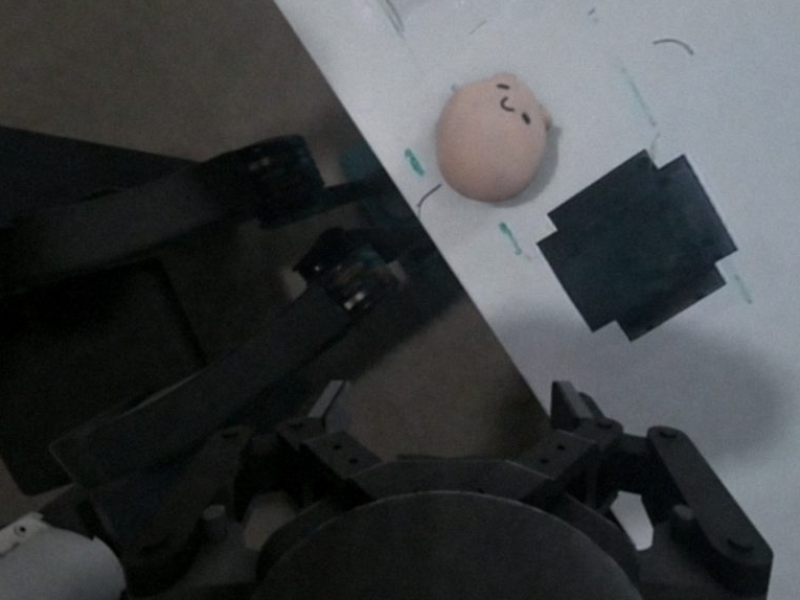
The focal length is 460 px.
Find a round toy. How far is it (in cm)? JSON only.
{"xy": [510, 133], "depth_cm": 33.6}
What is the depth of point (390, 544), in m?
0.06
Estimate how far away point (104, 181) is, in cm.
77.0
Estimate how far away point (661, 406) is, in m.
0.46
